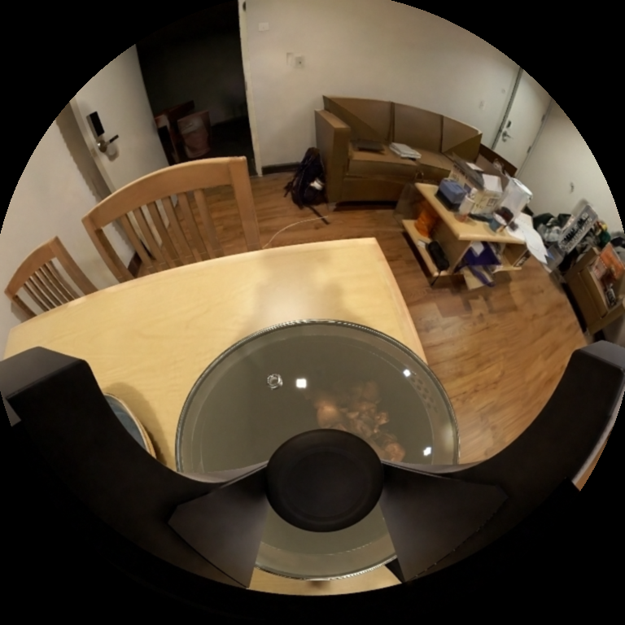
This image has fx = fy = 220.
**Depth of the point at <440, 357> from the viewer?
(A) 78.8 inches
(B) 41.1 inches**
(B) 41.1 inches

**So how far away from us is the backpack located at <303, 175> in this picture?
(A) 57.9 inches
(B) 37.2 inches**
(A) 57.9 inches

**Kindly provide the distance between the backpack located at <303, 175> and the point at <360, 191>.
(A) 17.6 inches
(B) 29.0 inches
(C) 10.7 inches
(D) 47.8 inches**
(A) 17.6 inches

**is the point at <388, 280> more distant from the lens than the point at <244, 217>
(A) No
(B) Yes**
(A) No

